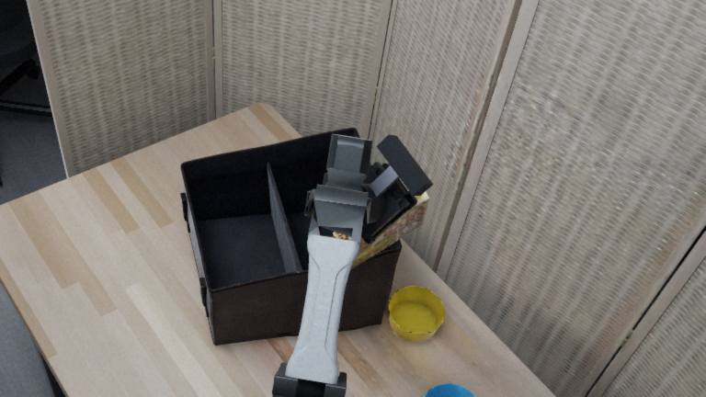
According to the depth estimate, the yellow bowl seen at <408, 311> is 1.63 m from the camera.
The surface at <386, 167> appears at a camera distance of 1.15 m.
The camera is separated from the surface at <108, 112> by 1.85 m.
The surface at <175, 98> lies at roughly 1.96 m from the camera.
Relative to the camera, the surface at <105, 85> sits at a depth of 1.79 m.
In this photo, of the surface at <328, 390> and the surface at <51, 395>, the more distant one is the surface at <51, 395>.
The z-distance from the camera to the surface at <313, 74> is 1.92 m.
